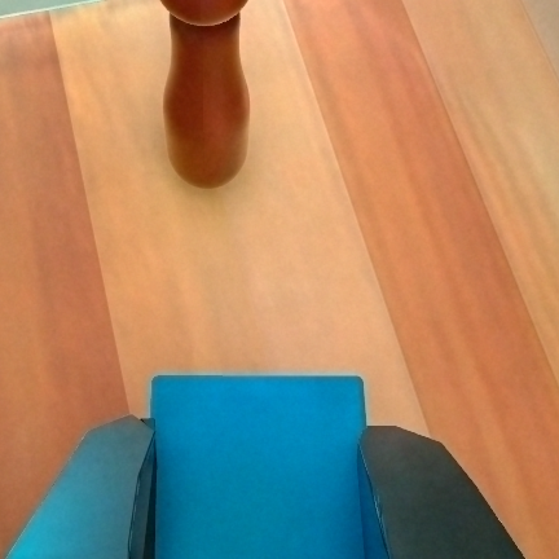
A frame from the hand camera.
In the end effector's own frame, reaching the dark red wooden skittle takes a move of 0.9cm left, 4.0cm up and 7.7cm forward.
